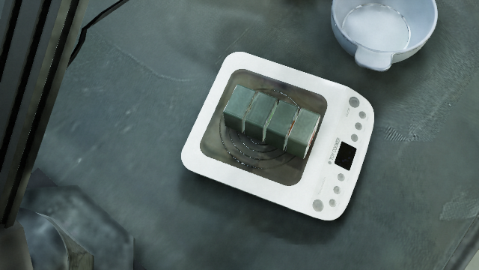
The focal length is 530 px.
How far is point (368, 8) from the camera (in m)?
0.659
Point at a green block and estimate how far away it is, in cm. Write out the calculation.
Position in the image: (301, 142)
Edge pixels: (293, 154), (311, 111)
Size in the image = √((311 − 293)² + (154 − 111)²) = 47 px
Actual size ≈ 5.0 cm
Distance = focal length × actual size / size in the image = 530 × 5.0 / 47 = 56.4 cm
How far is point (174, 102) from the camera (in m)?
0.619
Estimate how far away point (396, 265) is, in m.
0.540
